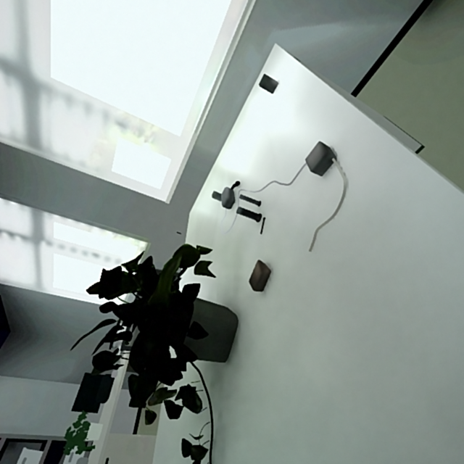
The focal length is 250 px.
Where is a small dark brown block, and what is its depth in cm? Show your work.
Location: (260, 280)
Endpoints: (253, 290), (265, 264)
Size in the image = √((265 − 253)² + (290 − 264)²) = 29 px
True size ≈ 6.5 cm
Distance = focal length × true size / size in the image = 250 × 6.5 / 29 = 56.0 cm
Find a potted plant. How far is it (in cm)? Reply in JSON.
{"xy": [194, 328], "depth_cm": 51.8}
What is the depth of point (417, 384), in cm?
25.6
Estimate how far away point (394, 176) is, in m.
0.362
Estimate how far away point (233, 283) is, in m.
0.758
